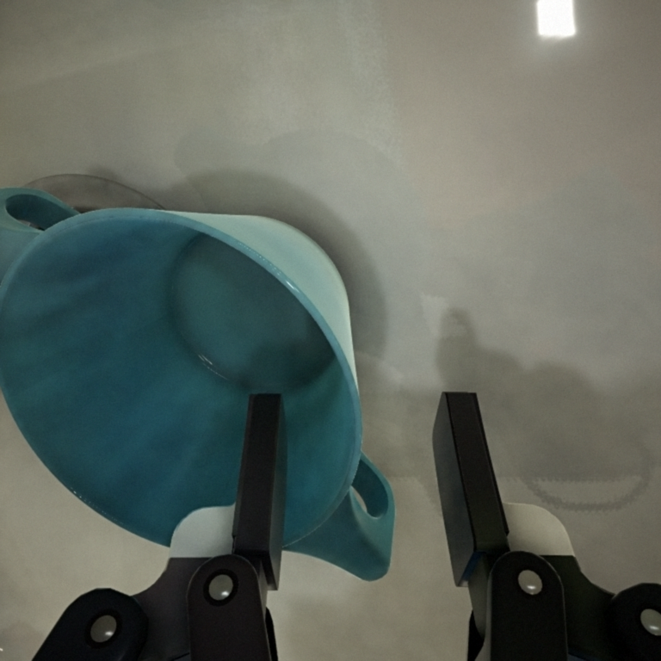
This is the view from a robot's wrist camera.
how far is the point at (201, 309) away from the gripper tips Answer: roughly 8.6cm
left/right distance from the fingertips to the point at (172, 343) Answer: From here, 6.4cm left.
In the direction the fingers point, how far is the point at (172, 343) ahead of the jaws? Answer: 5.5cm or so.
